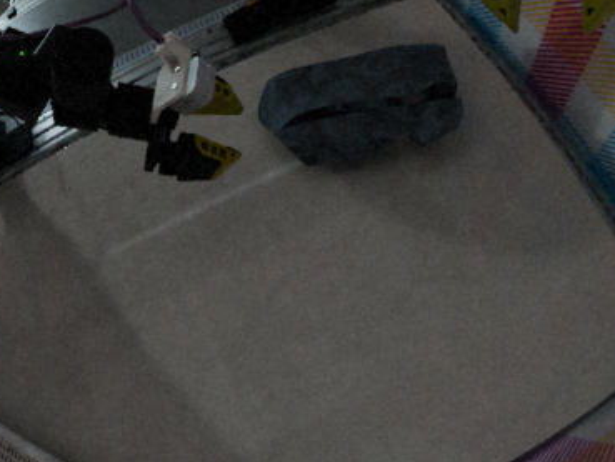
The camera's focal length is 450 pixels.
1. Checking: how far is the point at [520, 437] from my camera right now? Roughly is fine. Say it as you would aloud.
forty-six centimetres
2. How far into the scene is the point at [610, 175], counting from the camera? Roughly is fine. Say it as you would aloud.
fifty-seven centimetres
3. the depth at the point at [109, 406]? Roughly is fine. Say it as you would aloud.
fifty-four centimetres
